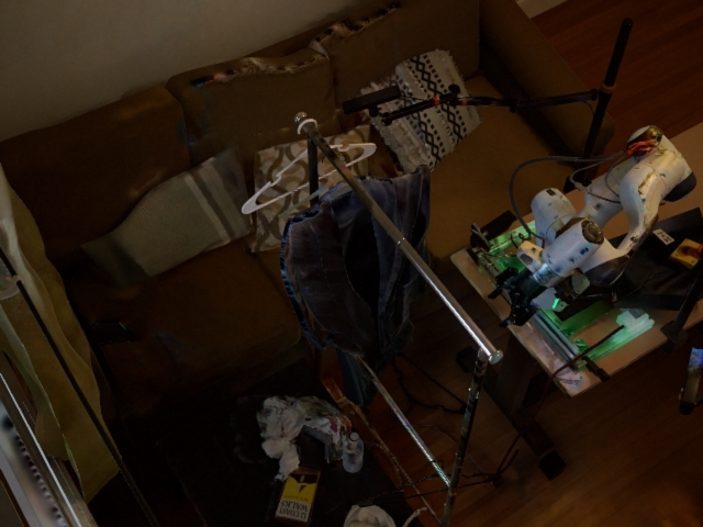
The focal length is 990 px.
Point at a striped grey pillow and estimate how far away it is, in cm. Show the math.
Pixel: (160, 245)
Edge pixels: (95, 262), (246, 187)
Size in the image = sqrt((246 - 95)^2 + (262 - 187)^2) = 169 px
True size: about 58.4 cm
Distance = focal length * true size / size in the image = 990 * 58.4 / 169 = 342.1 cm
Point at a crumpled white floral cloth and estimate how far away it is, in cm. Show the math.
Pixel: (296, 416)
Edge pixels: (262, 443), (345, 416)
Size in the image = sqrt((345 - 262)^2 + (443 - 416)^2) = 87 px
True size: about 28.6 cm
Distance = focal length * true size / size in the image = 990 * 28.6 / 87 = 325.4 cm
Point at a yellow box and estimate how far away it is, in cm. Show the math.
Pixel: (680, 257)
Edge pixels: (681, 268), (691, 240)
Size in the image = sqrt((691 - 681)^2 + (268 - 240)^2) = 30 px
True size: about 9.6 cm
Distance = focal length * true size / size in the image = 990 * 9.6 / 30 = 316.8 cm
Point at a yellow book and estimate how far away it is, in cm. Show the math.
Pixel: (301, 492)
Edge pixels: (280, 492), (313, 499)
Size in the image = sqrt((313 - 280)^2 + (499 - 492)^2) = 34 px
True size: about 10.6 cm
Distance = focal length * true size / size in the image = 990 * 10.6 / 34 = 308.6 cm
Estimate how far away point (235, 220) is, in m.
3.526
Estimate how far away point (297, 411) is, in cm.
313.1
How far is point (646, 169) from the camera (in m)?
2.490
